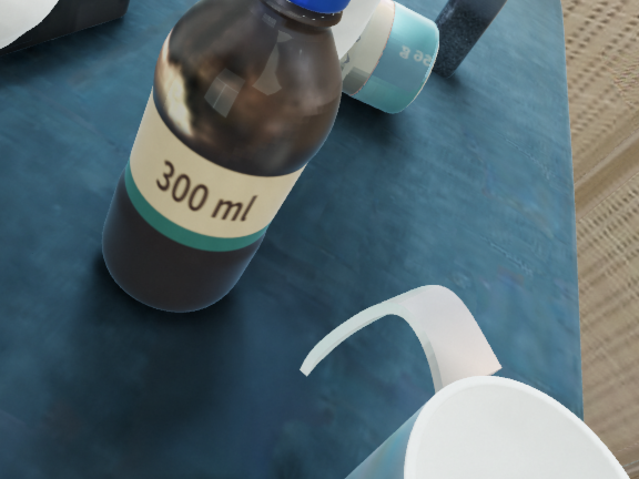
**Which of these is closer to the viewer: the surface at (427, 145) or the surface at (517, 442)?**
the surface at (517, 442)

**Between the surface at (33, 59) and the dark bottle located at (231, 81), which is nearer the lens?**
the dark bottle located at (231, 81)

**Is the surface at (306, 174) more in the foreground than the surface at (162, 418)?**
nope

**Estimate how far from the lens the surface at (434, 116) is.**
~460 millimeters

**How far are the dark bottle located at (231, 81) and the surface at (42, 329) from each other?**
~122 millimeters

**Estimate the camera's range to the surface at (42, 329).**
~225 millimeters

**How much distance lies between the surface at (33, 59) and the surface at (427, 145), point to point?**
~252 millimeters

